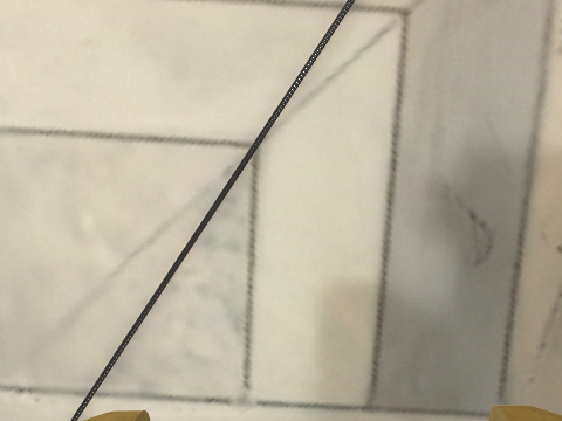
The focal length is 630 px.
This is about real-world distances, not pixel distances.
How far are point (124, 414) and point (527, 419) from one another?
2.17 inches

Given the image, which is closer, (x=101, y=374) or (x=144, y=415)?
(x=144, y=415)

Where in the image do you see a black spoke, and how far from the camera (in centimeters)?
[187,247], 26.4 centimeters

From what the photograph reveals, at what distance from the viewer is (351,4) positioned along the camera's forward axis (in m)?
0.241

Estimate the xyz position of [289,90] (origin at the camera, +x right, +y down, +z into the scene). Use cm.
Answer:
(0.4, -4.7, 24.9)

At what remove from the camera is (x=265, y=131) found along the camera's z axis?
253mm

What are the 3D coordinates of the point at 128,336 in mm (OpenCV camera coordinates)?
(-65, 54, 274)

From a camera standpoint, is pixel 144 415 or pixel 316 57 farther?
pixel 316 57

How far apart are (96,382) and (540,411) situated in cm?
23.0

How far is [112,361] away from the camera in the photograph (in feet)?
0.908

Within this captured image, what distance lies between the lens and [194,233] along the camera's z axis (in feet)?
0.864

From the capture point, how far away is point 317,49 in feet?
0.805

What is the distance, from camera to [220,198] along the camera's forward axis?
0.851ft

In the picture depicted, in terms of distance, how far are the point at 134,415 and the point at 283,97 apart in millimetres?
178

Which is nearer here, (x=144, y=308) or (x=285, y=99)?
(x=285, y=99)

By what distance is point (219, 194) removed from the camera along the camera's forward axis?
0.853ft

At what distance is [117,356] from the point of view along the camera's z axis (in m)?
0.276
